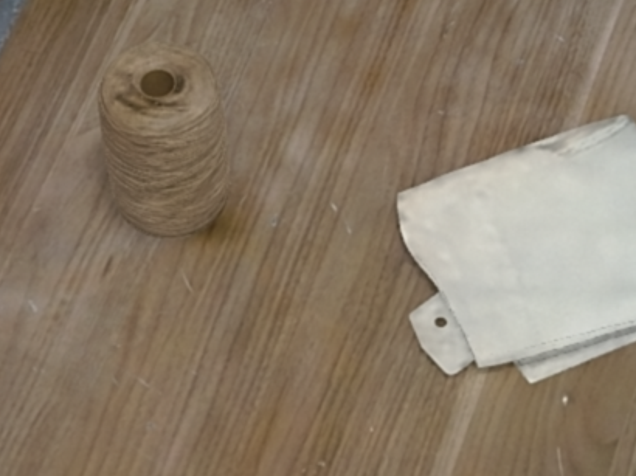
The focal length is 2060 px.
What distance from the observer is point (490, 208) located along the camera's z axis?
1177 mm

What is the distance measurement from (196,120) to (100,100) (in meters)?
0.055

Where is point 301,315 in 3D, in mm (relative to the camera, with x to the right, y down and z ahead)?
(-9, 44, 1156)

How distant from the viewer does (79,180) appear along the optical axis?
120.9 cm

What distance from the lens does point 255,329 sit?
3.775 feet

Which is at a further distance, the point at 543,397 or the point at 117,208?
the point at 117,208

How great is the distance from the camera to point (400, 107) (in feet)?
4.057

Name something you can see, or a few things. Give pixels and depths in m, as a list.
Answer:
- brown twine spool (169,95): 1.112 m
- white folded cloth (584,290): 1.148 m

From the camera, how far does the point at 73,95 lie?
1245 millimetres

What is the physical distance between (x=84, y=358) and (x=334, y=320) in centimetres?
14.1

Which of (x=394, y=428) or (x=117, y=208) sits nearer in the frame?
(x=394, y=428)

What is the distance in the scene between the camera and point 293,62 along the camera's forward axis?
1257mm

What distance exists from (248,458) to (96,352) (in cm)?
10.9

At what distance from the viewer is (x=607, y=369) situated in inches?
44.65

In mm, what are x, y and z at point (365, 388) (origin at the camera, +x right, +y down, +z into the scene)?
(26, 82, 1129)

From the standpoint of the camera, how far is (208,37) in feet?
4.162

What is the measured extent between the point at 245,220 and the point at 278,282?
4.7cm
